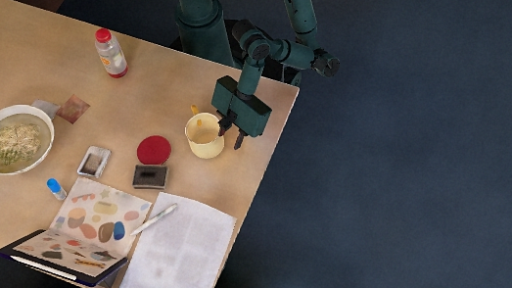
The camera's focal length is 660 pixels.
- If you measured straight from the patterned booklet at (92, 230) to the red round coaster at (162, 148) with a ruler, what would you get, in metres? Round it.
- 0.3 m
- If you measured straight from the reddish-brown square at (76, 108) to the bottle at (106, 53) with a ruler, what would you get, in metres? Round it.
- 0.2 m
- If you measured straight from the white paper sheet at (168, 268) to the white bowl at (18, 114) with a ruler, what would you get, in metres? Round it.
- 0.6 m
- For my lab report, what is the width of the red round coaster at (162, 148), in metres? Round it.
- 0.1 m
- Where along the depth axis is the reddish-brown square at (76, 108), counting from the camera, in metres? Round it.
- 1.9 m
